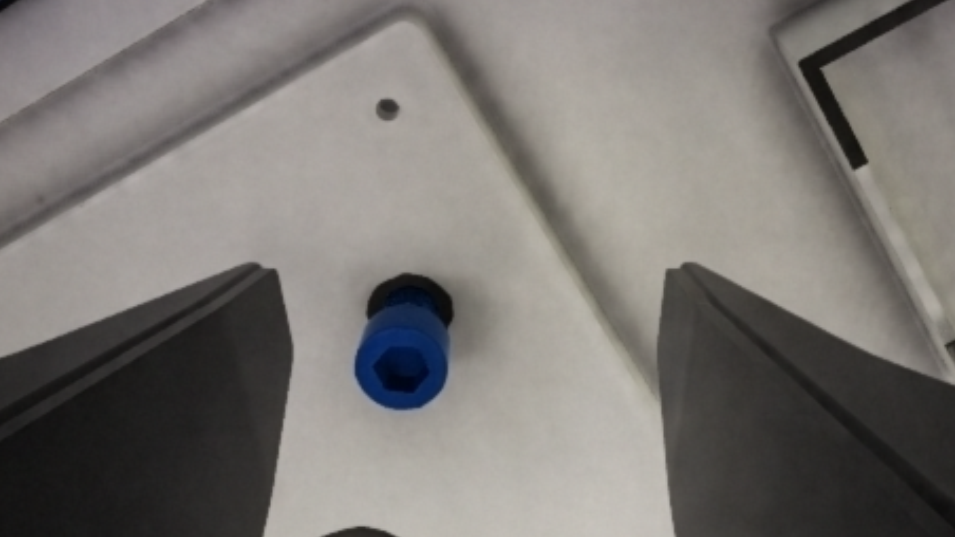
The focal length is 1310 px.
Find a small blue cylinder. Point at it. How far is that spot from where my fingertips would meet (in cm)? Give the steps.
Where the fingertips would meet: pixel (473, 304), depth ≈ 10.8 cm
Small blue cylinder: pixel (400, 347), depth ≈ 18.5 cm
Ahead = object depth - fingertip depth = 18.5 - 10.8 = 7.7 cm
Right of the fingertips ≈ -1.4 cm
Down from the fingertips ≈ 1.5 cm
Straight-line distance = √(ahead² + right² + down²) = √(7.7² + (-1.4)² + 1.5²) = 8.0 cm
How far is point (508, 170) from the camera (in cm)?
19.3
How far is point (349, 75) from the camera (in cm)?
18.7
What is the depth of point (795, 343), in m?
0.071
